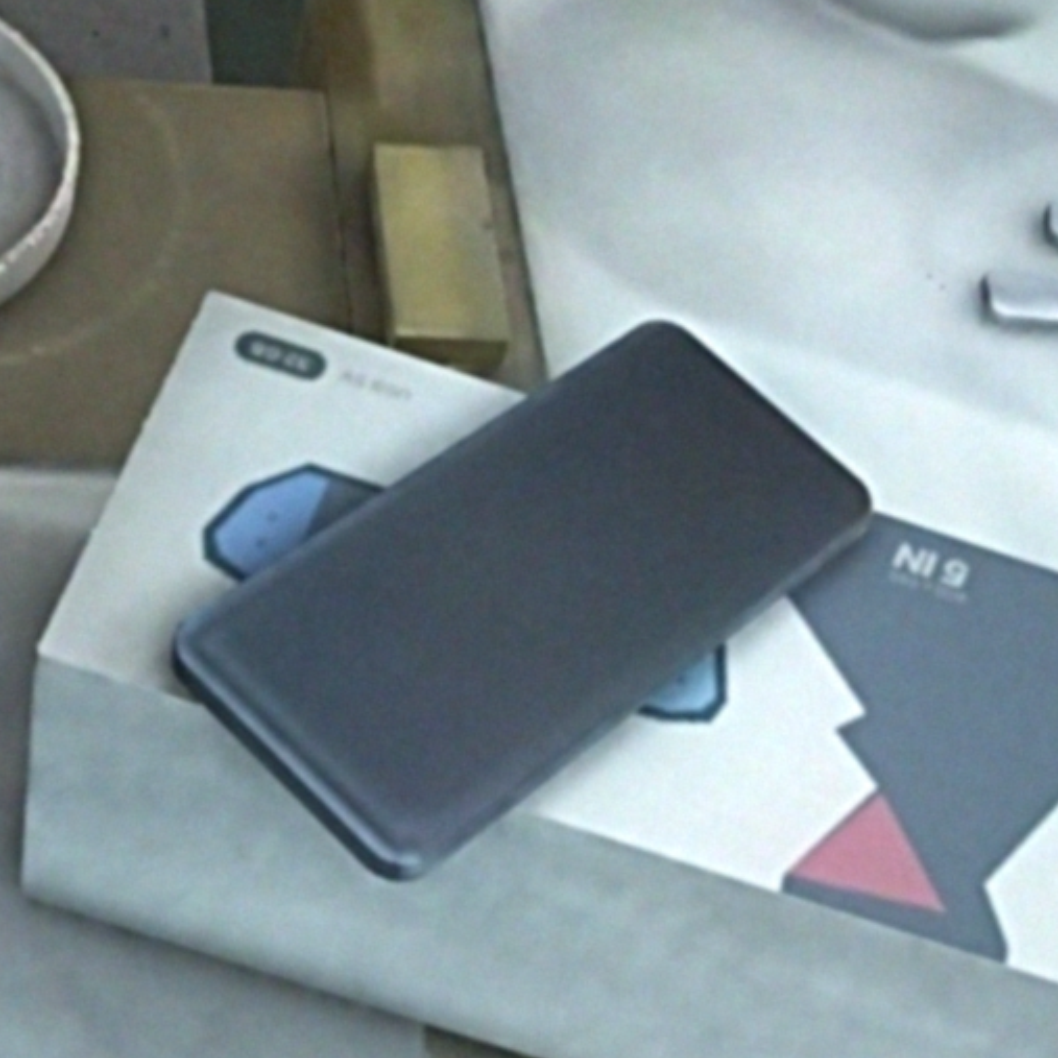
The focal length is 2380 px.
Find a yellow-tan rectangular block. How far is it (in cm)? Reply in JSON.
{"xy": [426, 222], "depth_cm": 69.1}
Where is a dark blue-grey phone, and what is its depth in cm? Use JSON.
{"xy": [391, 731], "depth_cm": 46.6}
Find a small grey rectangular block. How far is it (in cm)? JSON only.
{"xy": [1044, 295], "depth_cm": 73.6}
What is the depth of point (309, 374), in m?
0.525
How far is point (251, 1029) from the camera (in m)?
0.540
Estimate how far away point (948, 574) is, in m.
0.535
